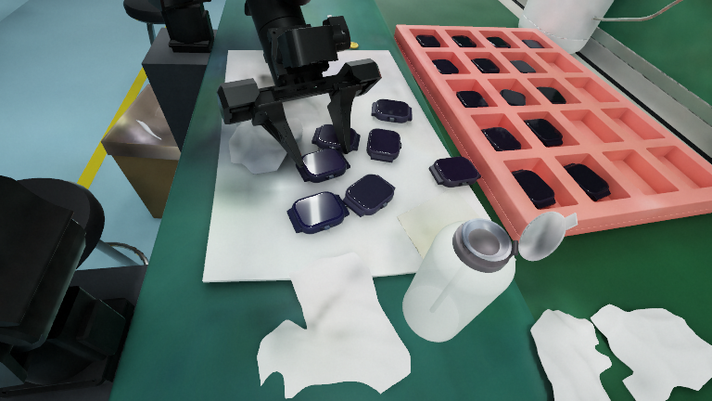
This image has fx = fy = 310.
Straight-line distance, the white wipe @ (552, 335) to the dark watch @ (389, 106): 13.6 inches.
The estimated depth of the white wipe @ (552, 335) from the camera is 11.3 inches.
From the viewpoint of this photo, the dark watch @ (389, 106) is 18.5 inches away.
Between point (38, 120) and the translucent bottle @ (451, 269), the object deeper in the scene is point (38, 120).
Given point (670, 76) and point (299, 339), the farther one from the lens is point (670, 76).
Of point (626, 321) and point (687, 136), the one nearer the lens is point (626, 321).
